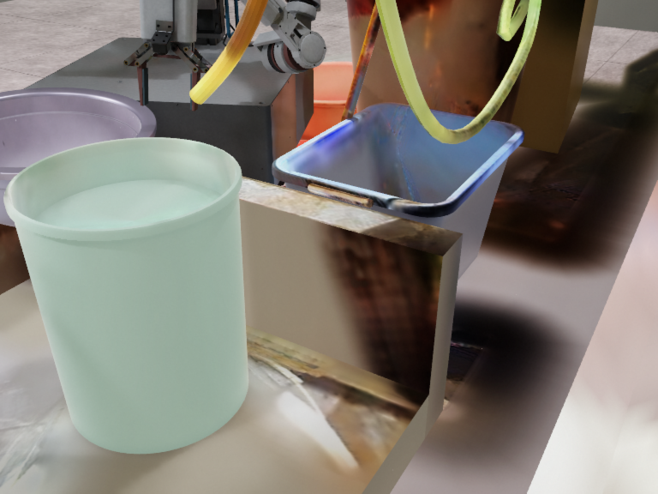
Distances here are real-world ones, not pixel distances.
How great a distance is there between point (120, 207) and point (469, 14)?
0.96 meters

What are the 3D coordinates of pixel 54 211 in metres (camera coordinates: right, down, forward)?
(-0.383, -0.050, 0.933)

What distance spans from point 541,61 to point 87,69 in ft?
4.36

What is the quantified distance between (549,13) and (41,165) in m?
1.62

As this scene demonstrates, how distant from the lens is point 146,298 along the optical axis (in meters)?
0.81

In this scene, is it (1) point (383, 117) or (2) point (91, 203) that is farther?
(1) point (383, 117)

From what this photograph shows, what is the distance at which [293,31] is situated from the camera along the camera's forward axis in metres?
1.21

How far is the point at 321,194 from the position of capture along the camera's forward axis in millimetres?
1211

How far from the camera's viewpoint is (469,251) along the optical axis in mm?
1493

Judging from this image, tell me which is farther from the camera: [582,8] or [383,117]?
[582,8]

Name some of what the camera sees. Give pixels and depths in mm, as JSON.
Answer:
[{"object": "long thin pole", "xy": [373, 27], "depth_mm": 1417}, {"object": "yellow-green hose", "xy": [419, 102], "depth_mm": 807}, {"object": "pale green bucket", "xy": [134, 270], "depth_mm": 786}, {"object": "orange hose", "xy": [244, 28], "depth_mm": 672}]

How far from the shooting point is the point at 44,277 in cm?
81.6

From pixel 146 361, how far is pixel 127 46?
120.5 cm

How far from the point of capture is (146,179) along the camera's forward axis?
3.368ft

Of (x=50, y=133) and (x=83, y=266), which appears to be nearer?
(x=83, y=266)

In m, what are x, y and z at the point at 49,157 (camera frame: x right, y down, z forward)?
(-0.392, -0.125, 0.937)

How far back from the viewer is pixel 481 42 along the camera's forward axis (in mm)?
1561

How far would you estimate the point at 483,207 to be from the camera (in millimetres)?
1453
